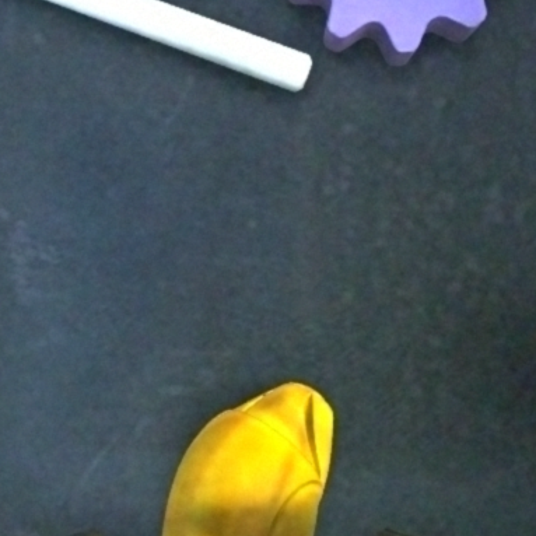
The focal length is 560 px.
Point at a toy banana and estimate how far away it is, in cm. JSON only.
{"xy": [252, 475], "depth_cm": 11.2}
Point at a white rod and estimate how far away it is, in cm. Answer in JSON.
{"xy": [177, 24], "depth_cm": 13.2}
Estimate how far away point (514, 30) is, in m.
0.13
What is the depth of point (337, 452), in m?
0.14
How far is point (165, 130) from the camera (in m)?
0.14
